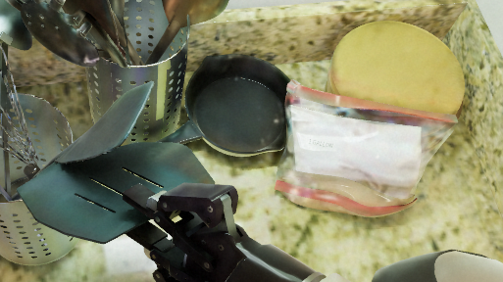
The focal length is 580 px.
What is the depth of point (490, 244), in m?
0.77
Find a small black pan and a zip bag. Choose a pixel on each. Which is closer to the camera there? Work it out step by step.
Small black pan: pixel (247, 102), depth ≈ 81.8 cm
Zip bag: pixel (337, 175), depth ≈ 73.1 cm
Depths: 73.1 < 81.8
Closer to the camera: zip bag
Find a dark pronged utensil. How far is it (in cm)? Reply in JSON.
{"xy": [45, 15], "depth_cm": 53.1}
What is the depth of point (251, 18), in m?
0.76
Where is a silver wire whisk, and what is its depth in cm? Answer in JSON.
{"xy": [31, 167], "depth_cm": 62.1}
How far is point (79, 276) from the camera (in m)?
0.69
